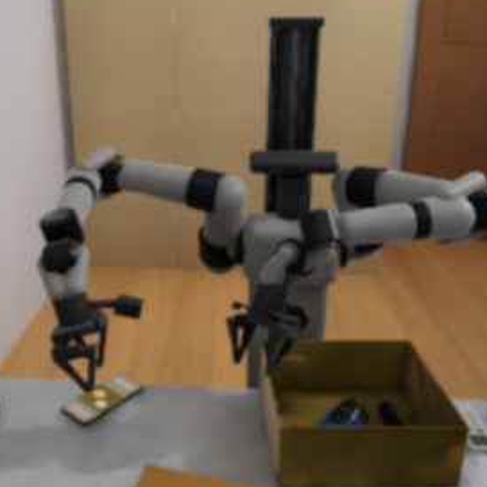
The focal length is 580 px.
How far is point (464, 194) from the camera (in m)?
0.955
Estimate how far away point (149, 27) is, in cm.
261.2
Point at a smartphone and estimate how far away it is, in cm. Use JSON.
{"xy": [110, 389], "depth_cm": 113.7}
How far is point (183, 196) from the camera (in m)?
1.187
